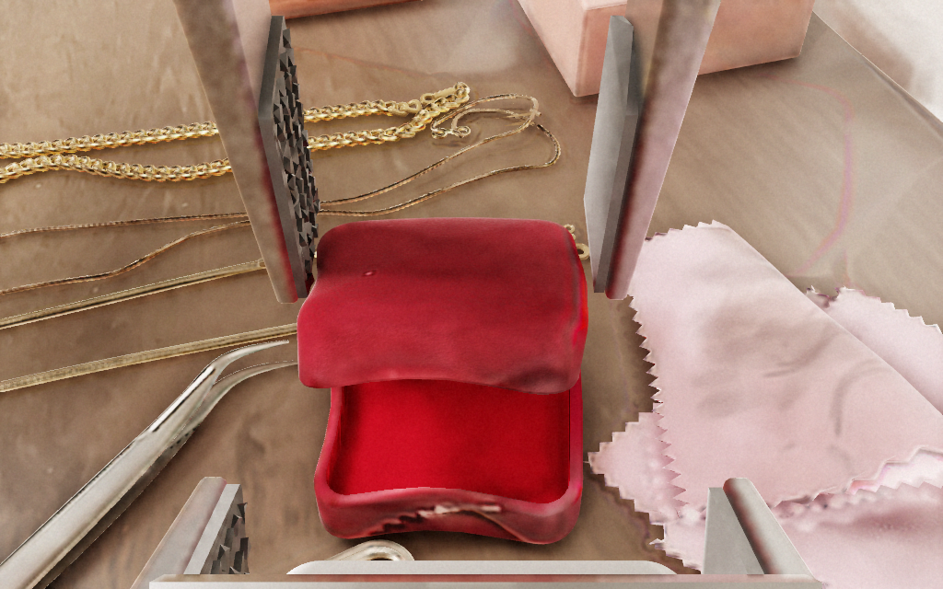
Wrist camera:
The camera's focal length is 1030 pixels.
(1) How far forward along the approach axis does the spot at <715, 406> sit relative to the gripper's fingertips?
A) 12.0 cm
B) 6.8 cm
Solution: B
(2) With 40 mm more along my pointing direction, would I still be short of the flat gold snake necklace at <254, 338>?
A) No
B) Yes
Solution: B
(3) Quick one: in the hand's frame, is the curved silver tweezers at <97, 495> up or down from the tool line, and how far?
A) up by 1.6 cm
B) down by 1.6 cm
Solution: B
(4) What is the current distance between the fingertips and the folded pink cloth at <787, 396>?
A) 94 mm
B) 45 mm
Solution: A
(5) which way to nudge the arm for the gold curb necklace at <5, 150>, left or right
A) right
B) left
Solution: B
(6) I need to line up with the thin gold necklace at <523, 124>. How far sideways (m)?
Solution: right by 0.014 m
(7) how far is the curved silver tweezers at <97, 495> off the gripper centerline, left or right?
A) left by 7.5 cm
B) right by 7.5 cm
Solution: A
